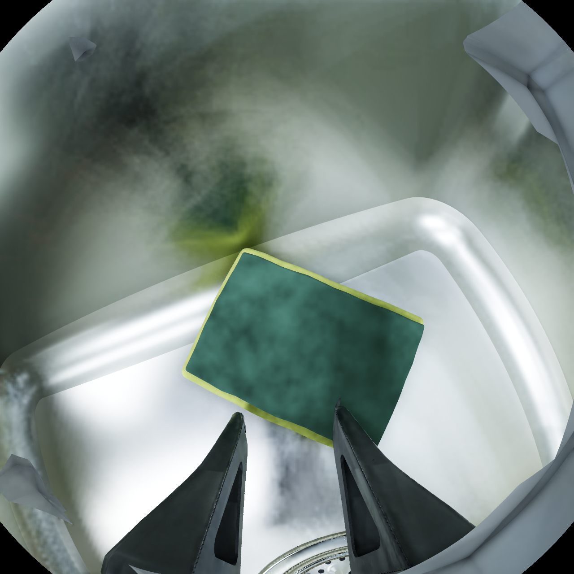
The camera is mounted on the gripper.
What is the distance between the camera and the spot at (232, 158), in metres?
0.083 m.

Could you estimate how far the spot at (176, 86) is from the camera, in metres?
0.053 m.

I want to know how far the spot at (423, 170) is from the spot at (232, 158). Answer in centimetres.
11.8 cm.

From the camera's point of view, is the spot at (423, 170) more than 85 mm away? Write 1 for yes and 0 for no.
1

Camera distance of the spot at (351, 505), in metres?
0.066 m.

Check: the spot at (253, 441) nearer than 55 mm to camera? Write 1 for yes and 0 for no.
0

